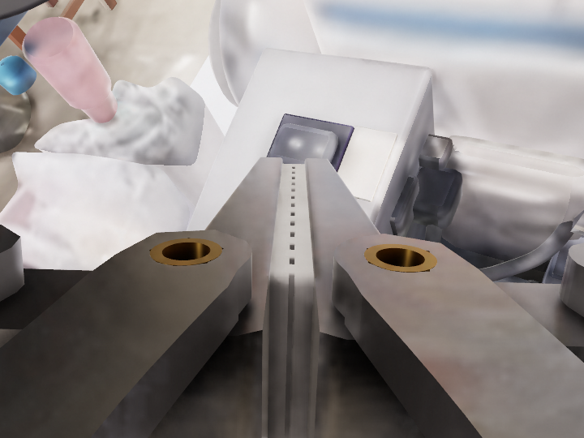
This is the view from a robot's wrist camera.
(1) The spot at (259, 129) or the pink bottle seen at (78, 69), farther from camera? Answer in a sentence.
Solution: I think the pink bottle seen at (78, 69).
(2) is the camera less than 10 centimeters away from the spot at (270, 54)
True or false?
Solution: false
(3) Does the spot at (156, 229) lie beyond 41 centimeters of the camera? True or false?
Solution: false
